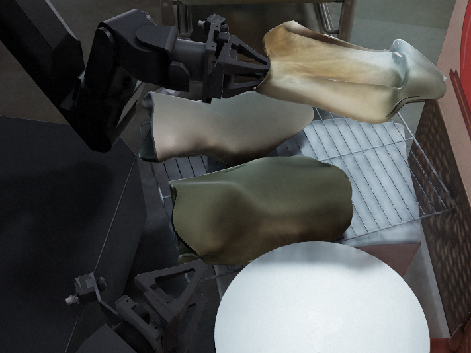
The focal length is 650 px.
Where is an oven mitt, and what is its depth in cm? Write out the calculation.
Location: (389, 77)
Endpoints: (269, 62), (445, 91)
Apparent span = sqrt((445 - 269)**2 + (91 - 62)**2) = 178 px
True span ~ 26.4 cm
Depth = focal length * true span / apparent span = 650 * 26.4 / 178 = 96.4 cm
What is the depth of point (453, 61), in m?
1.28
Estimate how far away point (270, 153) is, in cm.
132.7
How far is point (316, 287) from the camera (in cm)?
103.5
